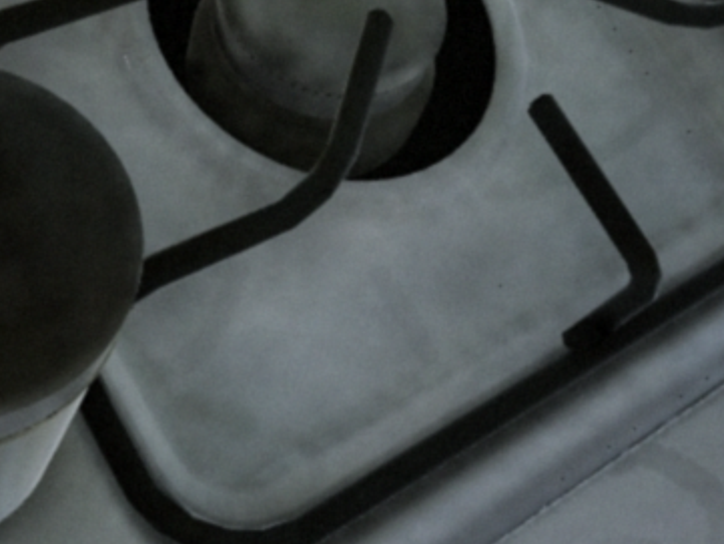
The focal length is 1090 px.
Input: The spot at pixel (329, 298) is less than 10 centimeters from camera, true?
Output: no
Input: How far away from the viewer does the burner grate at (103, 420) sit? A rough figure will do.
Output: It's 21 centimeters away.
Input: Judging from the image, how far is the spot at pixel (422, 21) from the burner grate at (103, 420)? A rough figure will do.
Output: About 14 centimeters, straight-line.
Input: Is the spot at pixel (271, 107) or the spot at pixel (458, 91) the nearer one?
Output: The spot at pixel (271, 107), it seems.
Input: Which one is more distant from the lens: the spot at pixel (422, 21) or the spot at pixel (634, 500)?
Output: The spot at pixel (422, 21) is the more distant one.
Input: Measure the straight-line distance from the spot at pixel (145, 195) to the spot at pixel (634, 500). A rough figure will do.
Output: I get 13 centimeters.
